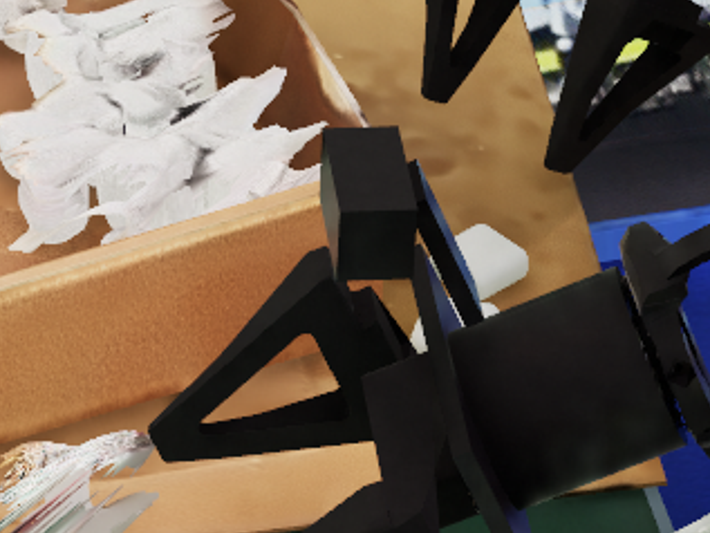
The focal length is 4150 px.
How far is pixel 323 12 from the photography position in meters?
1.762

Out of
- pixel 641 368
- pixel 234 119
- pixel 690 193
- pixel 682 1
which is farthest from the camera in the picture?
pixel 690 193

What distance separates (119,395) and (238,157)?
11.3cm

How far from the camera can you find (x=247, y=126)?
1.642 metres

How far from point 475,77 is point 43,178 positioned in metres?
0.198

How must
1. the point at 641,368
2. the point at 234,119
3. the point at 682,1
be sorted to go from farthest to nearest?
1. the point at 234,119
2. the point at 682,1
3. the point at 641,368

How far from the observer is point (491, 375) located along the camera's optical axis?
120.8 cm

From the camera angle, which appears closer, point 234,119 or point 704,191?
point 234,119

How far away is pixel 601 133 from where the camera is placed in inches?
61.45

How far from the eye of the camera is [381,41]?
5.718 ft

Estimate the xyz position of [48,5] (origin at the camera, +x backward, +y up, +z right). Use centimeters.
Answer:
(-174.2, 11.0, -12.9)

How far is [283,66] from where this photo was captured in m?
1.653

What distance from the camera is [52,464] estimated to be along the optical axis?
1432 mm

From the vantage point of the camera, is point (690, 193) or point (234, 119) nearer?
point (234, 119)

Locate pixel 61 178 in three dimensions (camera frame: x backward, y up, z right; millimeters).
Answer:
(-1629, 35, -115)

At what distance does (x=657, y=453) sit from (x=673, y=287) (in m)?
0.056

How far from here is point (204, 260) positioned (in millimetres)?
1534

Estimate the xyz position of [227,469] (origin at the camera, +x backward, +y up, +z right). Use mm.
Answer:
(-1526, -74, -47)

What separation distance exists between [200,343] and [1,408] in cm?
7.9

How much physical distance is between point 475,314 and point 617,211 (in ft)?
2.970

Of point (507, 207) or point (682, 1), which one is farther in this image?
point (507, 207)

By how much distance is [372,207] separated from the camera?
1.161m

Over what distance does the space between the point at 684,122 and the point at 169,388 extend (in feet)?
2.114
